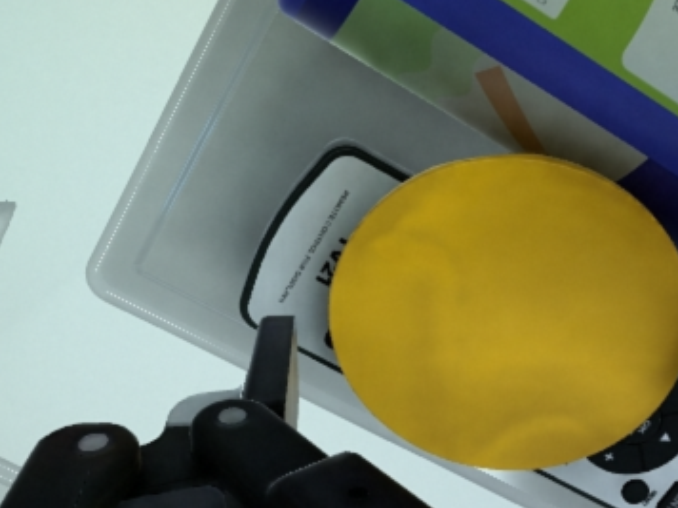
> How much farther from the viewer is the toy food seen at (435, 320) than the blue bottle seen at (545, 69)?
By about 0.023 m.
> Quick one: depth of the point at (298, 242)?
About 0.179 m.
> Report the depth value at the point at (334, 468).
The camera is 0.095 m from the point at (334, 468).
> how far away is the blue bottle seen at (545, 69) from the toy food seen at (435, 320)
Close to 0.055 m.
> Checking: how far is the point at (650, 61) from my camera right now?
Roughly 0.141 m.
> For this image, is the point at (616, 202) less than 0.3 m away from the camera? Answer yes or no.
Yes
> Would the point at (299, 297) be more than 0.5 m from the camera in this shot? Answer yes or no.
No
